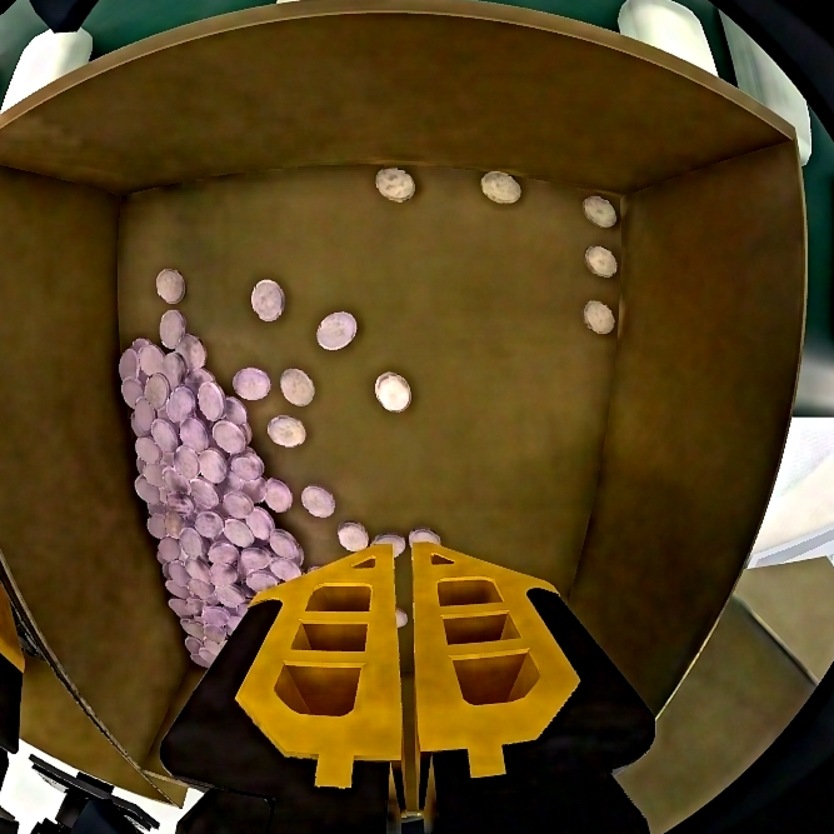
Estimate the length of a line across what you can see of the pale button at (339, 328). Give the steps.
True size ≈ 1.2 cm
Edge pixels: (317, 340), (355, 321)
Apparent size = √((355 - 317)² + (340 - 321)²) = 42 px
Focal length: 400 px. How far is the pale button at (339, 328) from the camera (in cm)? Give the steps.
Distance = focal length × true size / apparent size = 400 × 1.2 / 42 = 11.4 cm
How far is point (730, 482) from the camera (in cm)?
6.9
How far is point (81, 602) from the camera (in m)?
0.09
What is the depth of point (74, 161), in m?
0.06
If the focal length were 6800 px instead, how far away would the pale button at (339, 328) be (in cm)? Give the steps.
Distance = focal length × true size / apparent size = 6800 × 1.2 / 42 = 194.3 cm
